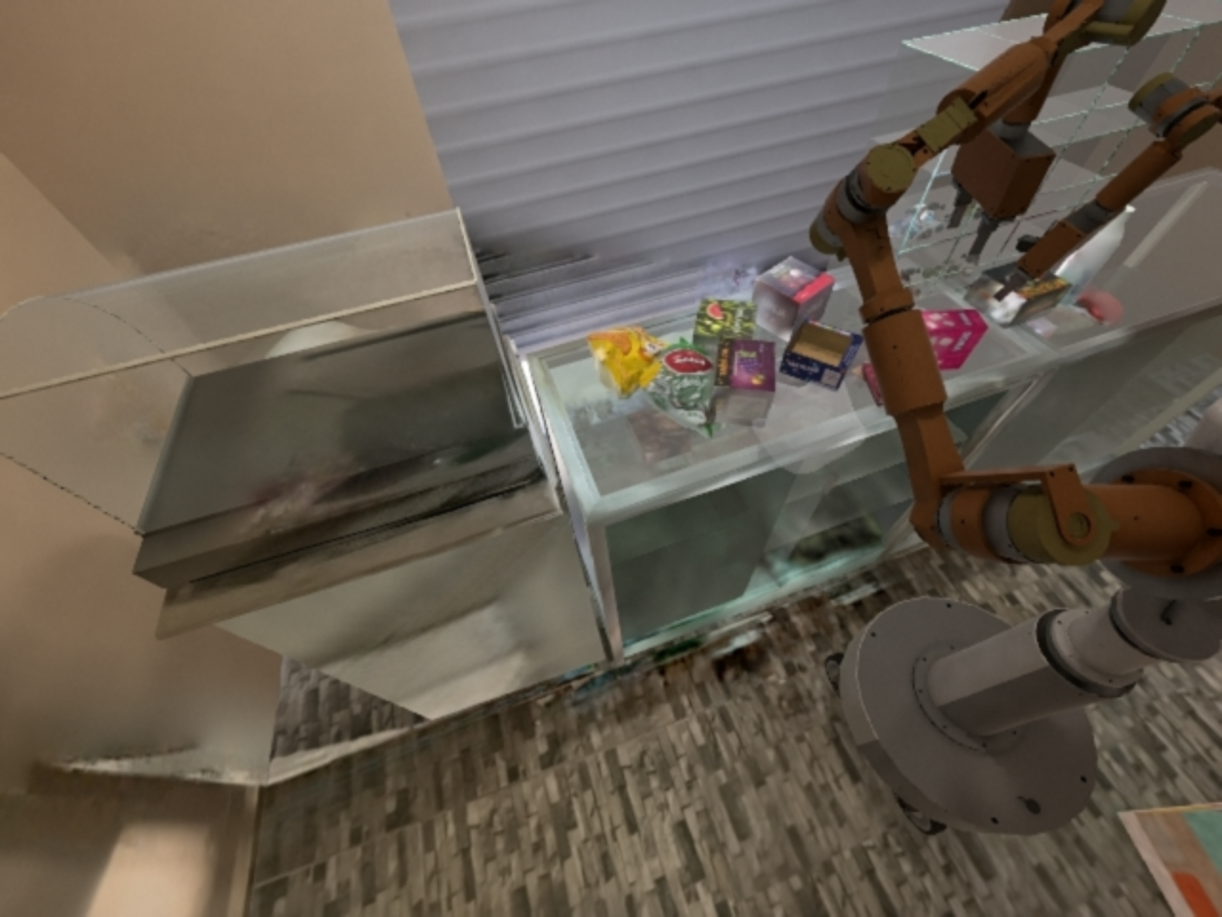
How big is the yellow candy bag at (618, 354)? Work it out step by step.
Actual span ≈ 13.5 cm
Opposite edges: (589, 334), (645, 372)
Span in pixels = √((645 - 589)² + (372 - 334)²) = 68 px
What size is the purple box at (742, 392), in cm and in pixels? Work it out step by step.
Actual span ≈ 16.7 cm
Opposite edges: (739, 425), (749, 340)
Span in pixels = √((749 - 739)² + (425 - 340)²) = 86 px
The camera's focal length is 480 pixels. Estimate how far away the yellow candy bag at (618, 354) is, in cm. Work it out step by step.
Depth = focal length × actual span / span in pixels = 480 × 13.5 / 68 = 95.3 cm
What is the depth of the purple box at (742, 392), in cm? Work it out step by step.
Depth = focal length × actual span / span in pixels = 480 × 16.7 / 86 = 93.2 cm
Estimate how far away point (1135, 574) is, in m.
0.553
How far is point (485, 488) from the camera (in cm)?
74.8
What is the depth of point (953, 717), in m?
1.174
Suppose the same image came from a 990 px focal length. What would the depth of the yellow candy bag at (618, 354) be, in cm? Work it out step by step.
Depth = focal length × actual span / span in pixels = 990 × 13.5 / 68 = 196.5 cm
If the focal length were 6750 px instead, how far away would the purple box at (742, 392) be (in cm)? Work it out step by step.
Depth = focal length × actual span / span in pixels = 6750 × 16.7 / 86 = 1310.8 cm
